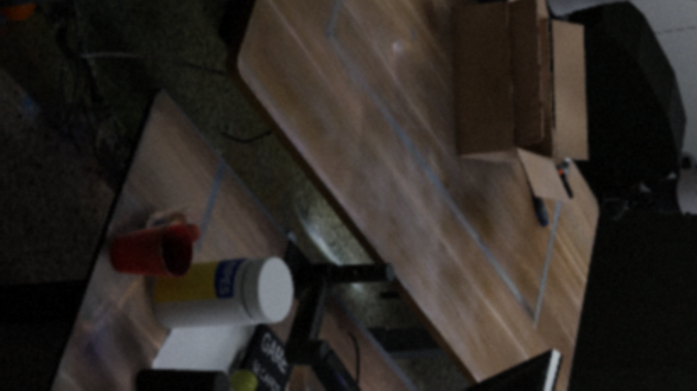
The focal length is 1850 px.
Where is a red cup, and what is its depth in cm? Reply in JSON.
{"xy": [140, 258], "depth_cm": 289.7}
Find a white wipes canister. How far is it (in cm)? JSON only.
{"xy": [221, 297], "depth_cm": 296.3}
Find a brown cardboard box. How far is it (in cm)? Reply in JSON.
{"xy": [502, 123], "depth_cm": 377.8}
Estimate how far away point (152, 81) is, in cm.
438.5
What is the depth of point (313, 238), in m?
4.994
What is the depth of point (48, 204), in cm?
398.7
